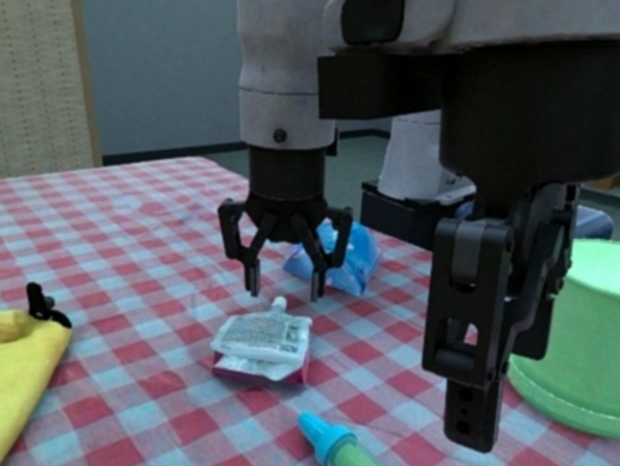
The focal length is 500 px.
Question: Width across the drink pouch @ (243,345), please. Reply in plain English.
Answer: roughly 8.4 cm

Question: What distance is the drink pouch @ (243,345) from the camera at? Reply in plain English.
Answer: Its depth is about 43.9 cm.

